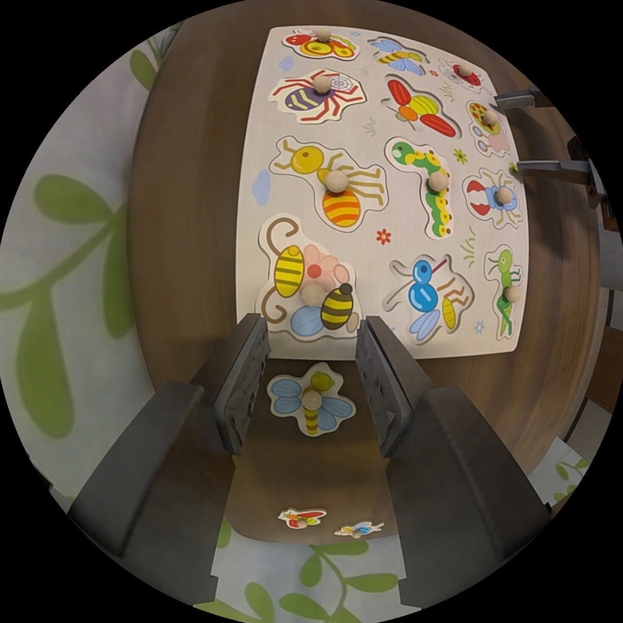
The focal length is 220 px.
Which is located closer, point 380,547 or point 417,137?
point 417,137

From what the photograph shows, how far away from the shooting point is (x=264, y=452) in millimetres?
159

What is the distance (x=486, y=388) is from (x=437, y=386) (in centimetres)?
6.1

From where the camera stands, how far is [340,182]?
3.86 inches

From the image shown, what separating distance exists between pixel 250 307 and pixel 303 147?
0.336 ft

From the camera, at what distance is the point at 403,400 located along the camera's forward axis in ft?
0.11

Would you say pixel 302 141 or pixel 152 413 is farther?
pixel 302 141

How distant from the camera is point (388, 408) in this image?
0.04m

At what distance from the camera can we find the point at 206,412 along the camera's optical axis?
2.9cm

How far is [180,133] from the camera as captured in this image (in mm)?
106

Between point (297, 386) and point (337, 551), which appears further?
point (337, 551)

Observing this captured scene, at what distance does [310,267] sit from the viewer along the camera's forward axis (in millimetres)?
120

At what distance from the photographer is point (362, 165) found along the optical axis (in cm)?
10.7

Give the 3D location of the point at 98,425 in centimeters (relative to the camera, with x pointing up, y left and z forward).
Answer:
(-7.6, 14.2, 8.2)

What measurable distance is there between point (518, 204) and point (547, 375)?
205mm

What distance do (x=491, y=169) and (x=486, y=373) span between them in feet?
0.55

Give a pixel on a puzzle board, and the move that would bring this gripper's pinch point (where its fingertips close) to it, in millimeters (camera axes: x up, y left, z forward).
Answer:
(417, 108), offset (157, -77, 28)

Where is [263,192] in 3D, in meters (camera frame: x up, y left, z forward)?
(0.068, 0.028, 0.112)
